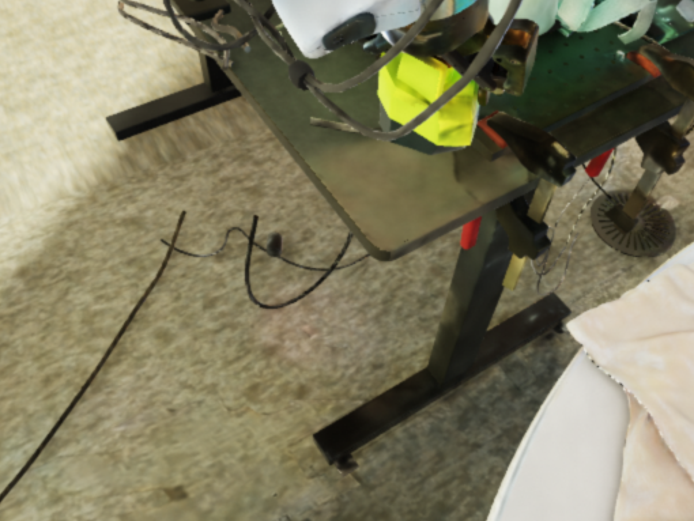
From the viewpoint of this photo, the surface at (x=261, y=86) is 0.7 m away.
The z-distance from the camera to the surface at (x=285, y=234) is 1.5 m.
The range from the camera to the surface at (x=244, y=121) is 1.8 m.
